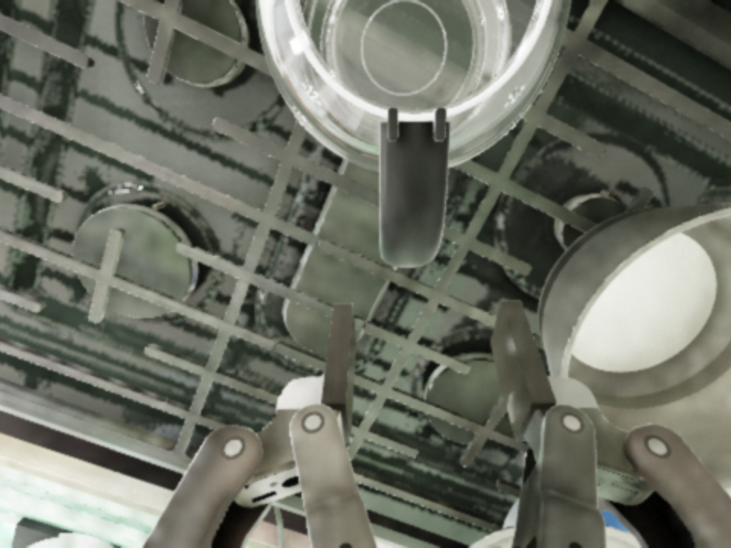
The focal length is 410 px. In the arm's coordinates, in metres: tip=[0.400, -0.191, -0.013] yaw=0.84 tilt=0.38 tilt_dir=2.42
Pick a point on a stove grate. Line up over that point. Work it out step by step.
Stove grate: pixel (625, 72)
Spot straight below the gripper: (413, 264)
Gap right in the image ≈ 0.149 m
Gap up in the image ≈ 0.101 m
Image right, in the arm's axes = (cos(yaw), sin(yaw)) = (cos(0.84), sin(0.84)) = (0.667, 0.745)
Image up, in the arm's axes = (-sin(yaw), cos(yaw)) = (-0.745, 0.667)
Move = gap right × image right + gap up × image up = 0.149 × (0.667, 0.745) + 0.101 × (-0.745, 0.667) = (0.024, 0.178) m
New position = tip + move = (0.400, -0.191) + (0.024, 0.178) = (0.424, -0.013) m
Distance to move = √(0.024² + 0.178²) = 0.180 m
Lined up before the move (within 0.02 m)? 0.180 ≥ 0.02, so no
